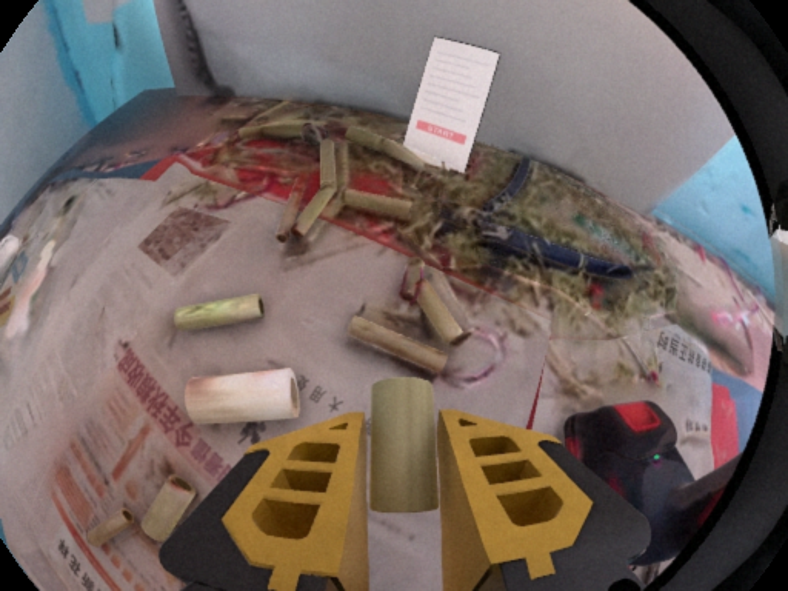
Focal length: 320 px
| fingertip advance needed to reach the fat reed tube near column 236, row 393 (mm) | 54 |
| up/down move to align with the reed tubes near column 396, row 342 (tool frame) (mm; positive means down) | +35 |
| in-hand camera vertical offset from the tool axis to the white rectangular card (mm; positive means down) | -144 |
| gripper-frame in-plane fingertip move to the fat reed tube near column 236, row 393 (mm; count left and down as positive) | +90, +42 |
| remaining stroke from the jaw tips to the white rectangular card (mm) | 274 |
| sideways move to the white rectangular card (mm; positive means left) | -63 |
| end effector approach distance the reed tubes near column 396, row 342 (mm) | 101 |
